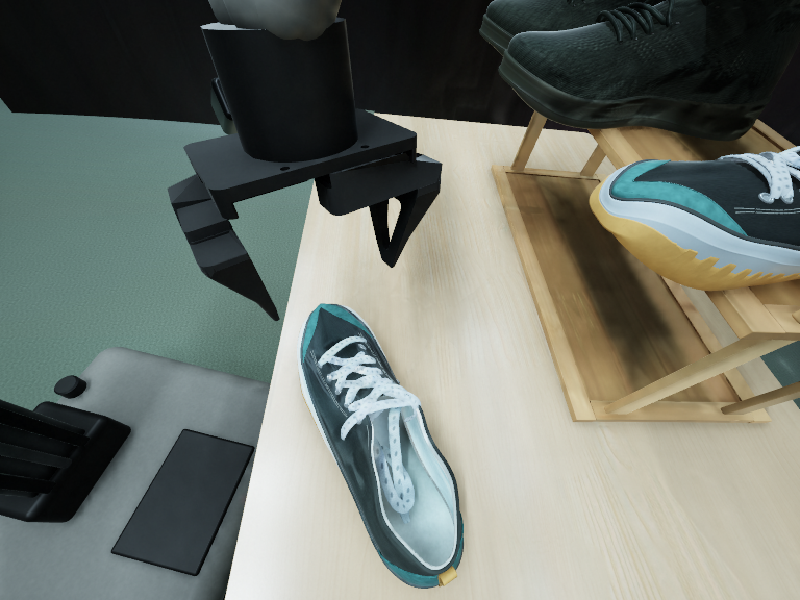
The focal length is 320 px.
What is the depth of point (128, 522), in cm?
54.2
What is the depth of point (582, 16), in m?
0.34
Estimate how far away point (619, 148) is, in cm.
29.5
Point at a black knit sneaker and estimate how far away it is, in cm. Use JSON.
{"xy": [682, 89], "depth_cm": 29.5}
